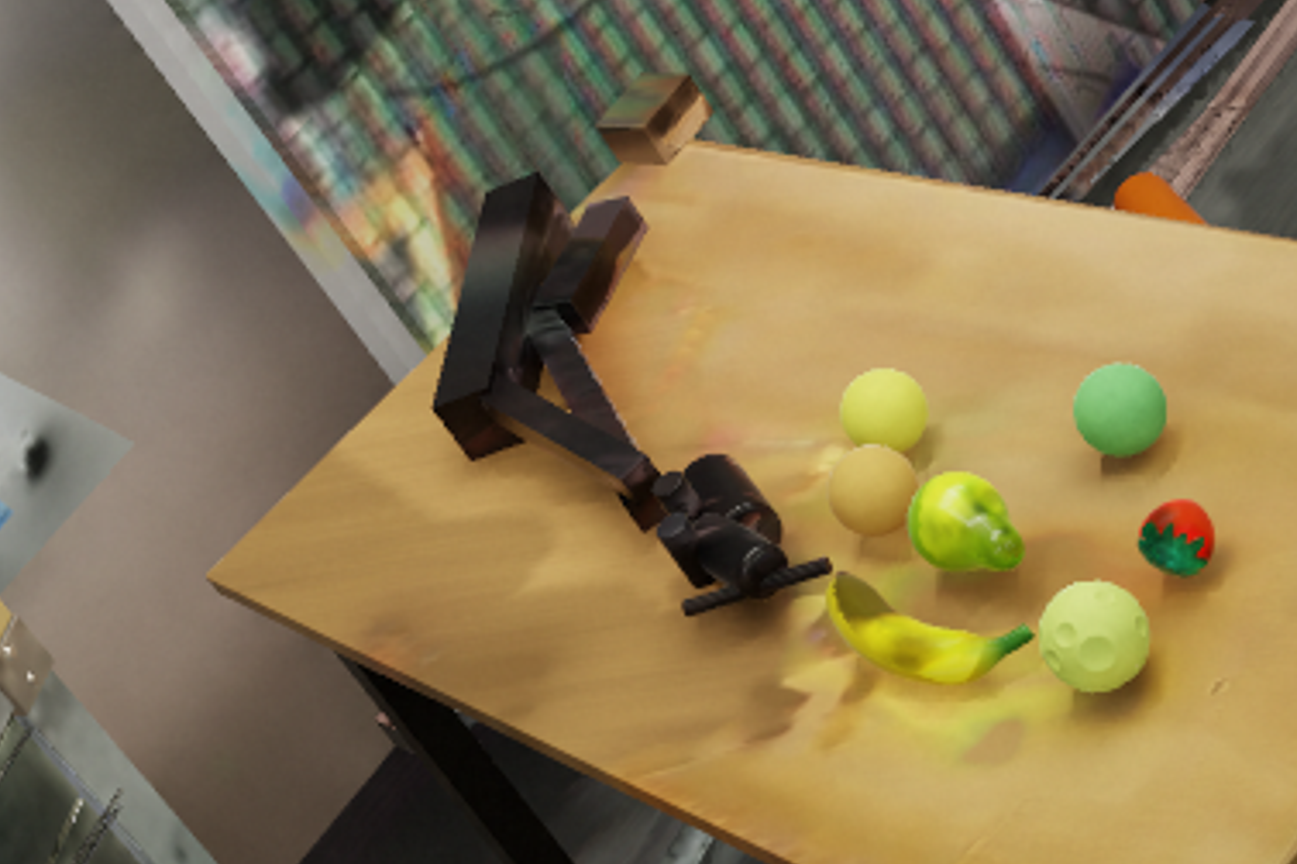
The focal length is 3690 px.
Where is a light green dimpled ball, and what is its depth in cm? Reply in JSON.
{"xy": [1085, 655], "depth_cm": 218.5}
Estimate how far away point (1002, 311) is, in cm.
258.1
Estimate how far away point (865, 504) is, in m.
2.419
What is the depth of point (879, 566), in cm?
243.7
